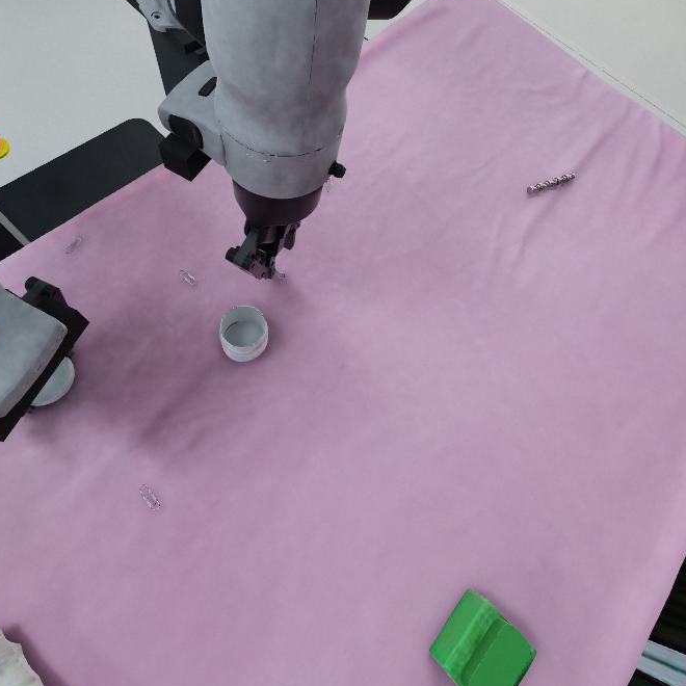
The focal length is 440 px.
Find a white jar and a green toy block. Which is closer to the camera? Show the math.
White jar: pixel (251, 325), depth ≈ 48.5 cm
Green toy block: pixel (478, 639), depth ≈ 36.0 cm
Comparison: 36.0 < 48.5
Closer to the camera: green toy block
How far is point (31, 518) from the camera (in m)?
0.39
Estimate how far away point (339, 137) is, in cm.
29.4
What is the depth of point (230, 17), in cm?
20.2
